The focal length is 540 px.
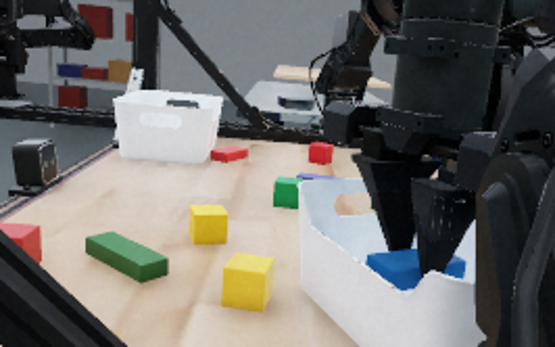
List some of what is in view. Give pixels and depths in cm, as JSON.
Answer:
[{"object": "yellow cube", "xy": [249, 283], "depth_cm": 37.2}, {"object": "white bin", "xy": [142, 130], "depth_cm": 78.6}, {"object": "green long block", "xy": [124, 251], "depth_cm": 42.7}]

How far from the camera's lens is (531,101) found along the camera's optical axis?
0.168 metres

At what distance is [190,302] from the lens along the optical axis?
38.5 cm

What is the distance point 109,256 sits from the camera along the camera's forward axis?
431 millimetres

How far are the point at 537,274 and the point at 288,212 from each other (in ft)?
1.611

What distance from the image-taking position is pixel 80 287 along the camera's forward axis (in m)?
0.396

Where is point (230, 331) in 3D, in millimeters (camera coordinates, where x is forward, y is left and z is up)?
(348, 29, -102)

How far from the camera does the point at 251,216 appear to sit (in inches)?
23.06

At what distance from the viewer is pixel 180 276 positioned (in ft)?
1.392

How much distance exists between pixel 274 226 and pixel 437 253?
0.256 meters

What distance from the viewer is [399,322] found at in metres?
0.288

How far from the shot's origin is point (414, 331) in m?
0.275

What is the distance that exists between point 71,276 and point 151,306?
76mm

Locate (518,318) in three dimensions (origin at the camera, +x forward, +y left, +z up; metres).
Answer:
(0.119, -0.056, -0.033)
